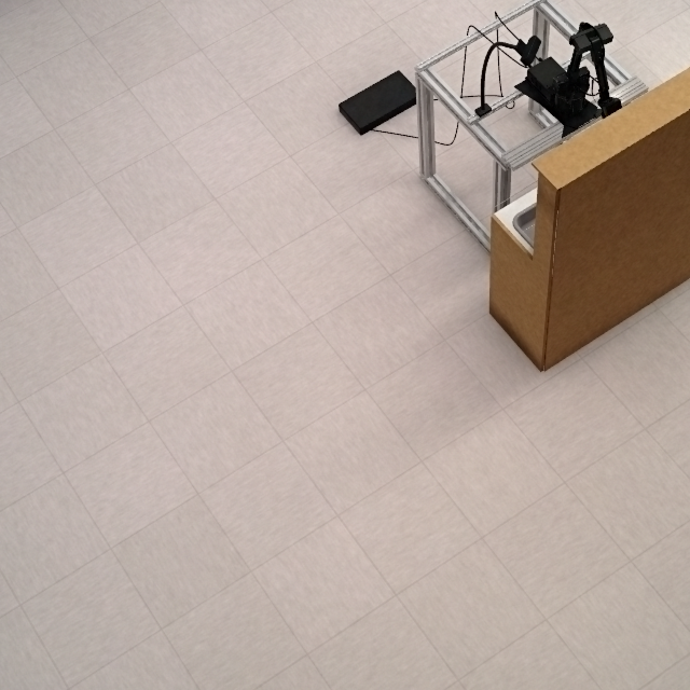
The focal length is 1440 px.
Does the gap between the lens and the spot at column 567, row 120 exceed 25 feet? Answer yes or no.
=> No.
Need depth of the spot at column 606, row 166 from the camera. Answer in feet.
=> 12.1 feet.
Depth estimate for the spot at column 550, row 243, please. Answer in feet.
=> 12.7 feet.
